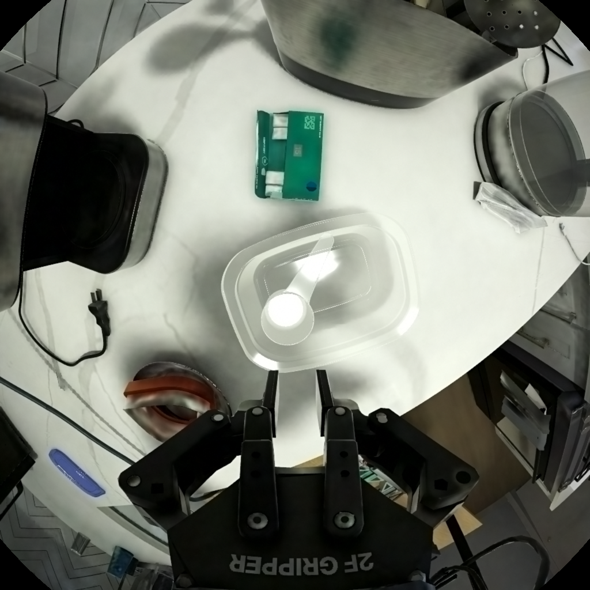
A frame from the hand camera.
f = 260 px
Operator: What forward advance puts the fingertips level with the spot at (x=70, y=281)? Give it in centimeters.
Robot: 12.1
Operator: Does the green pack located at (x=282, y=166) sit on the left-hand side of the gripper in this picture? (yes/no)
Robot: yes
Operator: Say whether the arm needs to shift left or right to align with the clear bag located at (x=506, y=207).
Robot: right
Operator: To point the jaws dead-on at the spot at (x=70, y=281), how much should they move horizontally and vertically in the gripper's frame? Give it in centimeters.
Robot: left by 30.3 / up by 4.3
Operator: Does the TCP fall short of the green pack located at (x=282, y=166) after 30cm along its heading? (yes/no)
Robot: no
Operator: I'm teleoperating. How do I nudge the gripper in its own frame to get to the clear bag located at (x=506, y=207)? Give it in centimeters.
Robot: right by 24.6 / up by 13.3 / forward by 10.9
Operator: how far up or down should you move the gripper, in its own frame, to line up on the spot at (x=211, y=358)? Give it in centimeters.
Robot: down by 5.2
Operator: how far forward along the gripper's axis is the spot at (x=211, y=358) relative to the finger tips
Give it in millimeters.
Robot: 121
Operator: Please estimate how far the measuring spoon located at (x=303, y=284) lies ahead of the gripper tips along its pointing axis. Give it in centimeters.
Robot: 9.4
